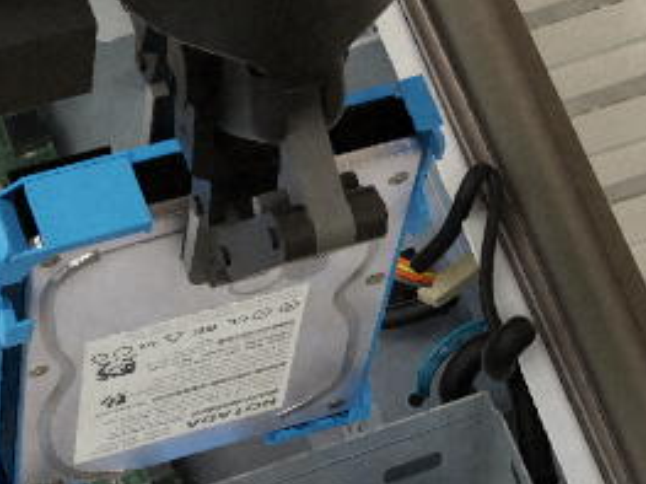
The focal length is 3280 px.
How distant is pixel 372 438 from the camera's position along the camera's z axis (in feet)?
3.32

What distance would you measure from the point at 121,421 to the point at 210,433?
37mm

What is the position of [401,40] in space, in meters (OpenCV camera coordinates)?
(0.025, -0.064, 1.052)

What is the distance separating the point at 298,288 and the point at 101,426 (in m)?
0.07

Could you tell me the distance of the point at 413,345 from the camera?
1080 mm

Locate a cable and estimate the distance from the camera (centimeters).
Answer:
(499,345), 99.7 centimeters

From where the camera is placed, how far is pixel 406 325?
3.506 ft

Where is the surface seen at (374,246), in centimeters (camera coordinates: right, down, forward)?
(1.3, 0.1, 84.8)

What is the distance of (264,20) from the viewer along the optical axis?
0.68m

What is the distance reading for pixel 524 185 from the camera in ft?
3.38

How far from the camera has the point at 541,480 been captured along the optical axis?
100.9cm

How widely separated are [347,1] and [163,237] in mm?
134

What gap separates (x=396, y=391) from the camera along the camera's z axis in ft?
3.52

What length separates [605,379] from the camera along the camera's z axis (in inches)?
39.31
